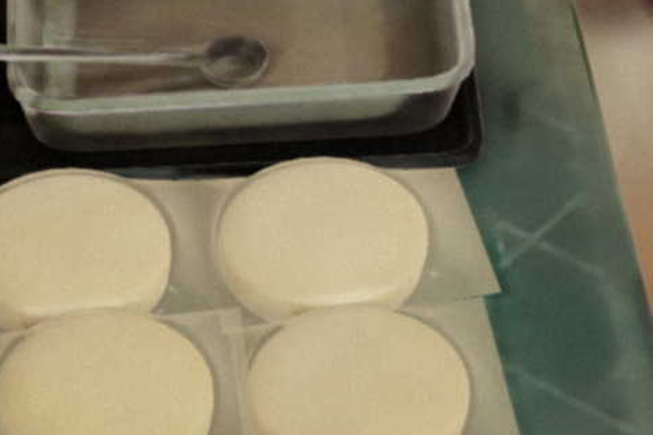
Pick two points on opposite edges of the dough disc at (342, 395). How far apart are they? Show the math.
Actual size ≈ 18.6 cm
Opposite edges: (243, 406), (504, 378)
Size in pixels = √((504 - 243)² + (406 - 378)²) = 262 px
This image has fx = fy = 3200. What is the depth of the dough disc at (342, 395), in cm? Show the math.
Distance from the camera = focal length · actual size / size in pixels = 3200 · 18.6 / 262 = 227.2 cm
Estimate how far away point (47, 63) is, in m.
2.472
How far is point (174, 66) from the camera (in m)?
2.469
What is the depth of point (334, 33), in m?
2.497
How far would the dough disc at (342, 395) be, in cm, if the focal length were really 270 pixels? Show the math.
Distance from the camera = focal length · actual size / size in pixels = 270 · 18.6 / 262 = 19.2 cm
